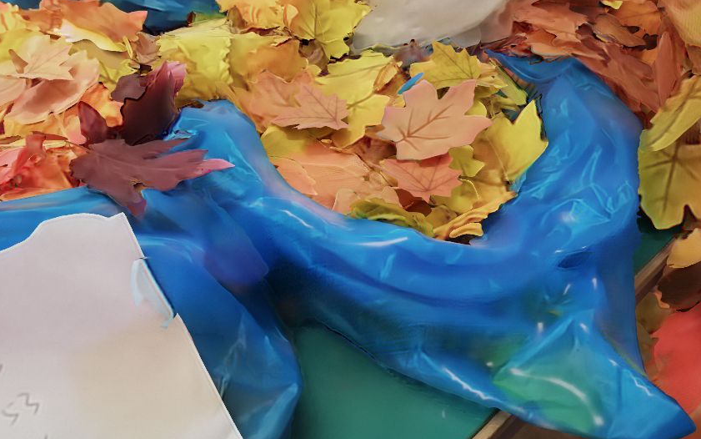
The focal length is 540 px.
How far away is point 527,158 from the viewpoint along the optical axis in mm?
444

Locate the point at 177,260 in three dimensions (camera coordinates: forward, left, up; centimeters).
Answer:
(24.3, 7.9, -1.9)

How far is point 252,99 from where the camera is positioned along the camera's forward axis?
489mm

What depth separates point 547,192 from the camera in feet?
1.238

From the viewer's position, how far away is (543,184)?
1.264 feet

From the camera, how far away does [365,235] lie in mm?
308

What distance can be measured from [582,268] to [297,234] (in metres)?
0.183

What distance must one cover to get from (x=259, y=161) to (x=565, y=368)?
0.763ft

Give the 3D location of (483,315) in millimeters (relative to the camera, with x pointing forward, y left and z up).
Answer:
(318, -78, -57)

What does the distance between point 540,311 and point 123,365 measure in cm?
23.8

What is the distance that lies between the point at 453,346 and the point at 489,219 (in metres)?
0.107

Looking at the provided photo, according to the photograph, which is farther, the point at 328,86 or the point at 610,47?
the point at 610,47

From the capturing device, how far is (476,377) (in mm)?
317

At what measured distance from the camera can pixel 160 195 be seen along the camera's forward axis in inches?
11.69

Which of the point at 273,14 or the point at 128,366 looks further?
the point at 273,14

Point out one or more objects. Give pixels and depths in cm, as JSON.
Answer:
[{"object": "blue plastic bag", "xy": [504, 349], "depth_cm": 32.6}, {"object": "orange maple leaf", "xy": [422, 181], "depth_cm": 38.7}, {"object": "white plastic bag", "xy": [399, 14], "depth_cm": 53.8}, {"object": "pale peach maple leaf", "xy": [48, 67], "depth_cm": 40.0}]

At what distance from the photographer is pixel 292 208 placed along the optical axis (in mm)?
310

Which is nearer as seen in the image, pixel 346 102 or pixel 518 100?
pixel 346 102
